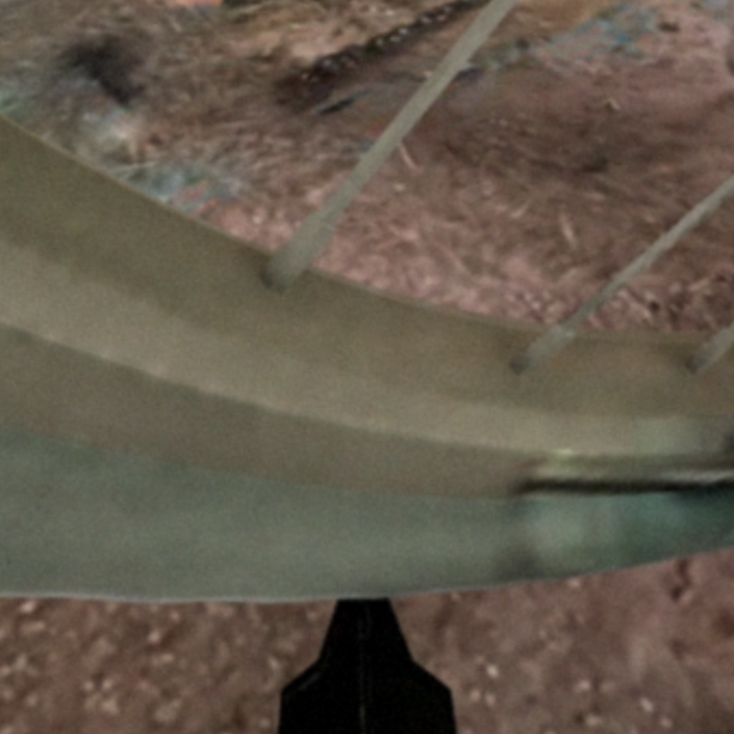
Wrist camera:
Q: Determine whether the gripper is lined up with the point at 700,535 to a tolerance of 3 centimetres. (Y/N)
A: N
Q: how far till the fingertips are even with the point at 700,535
A: 0.5 centimetres
